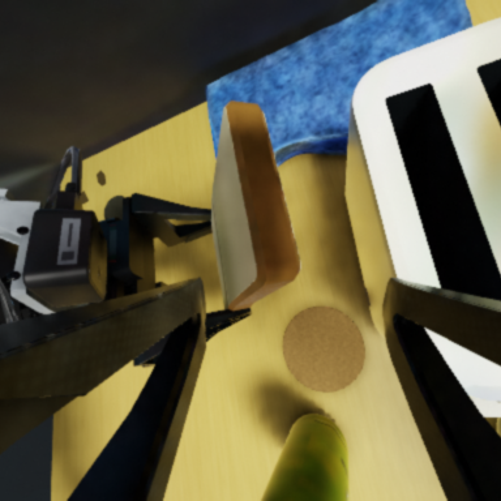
How wide is the brown round coaster from the gripper's point of view, in cm? A rough figure will do. Just the number.

10

Need the farther of the brown round coaster and the bread slice from the camera.

brown round coaster

Based on this photo, what's the distance between the brown round coaster at (325, 350) and the bread slice at (244, 227), in cm? A rough figure will do. Just the number.

24

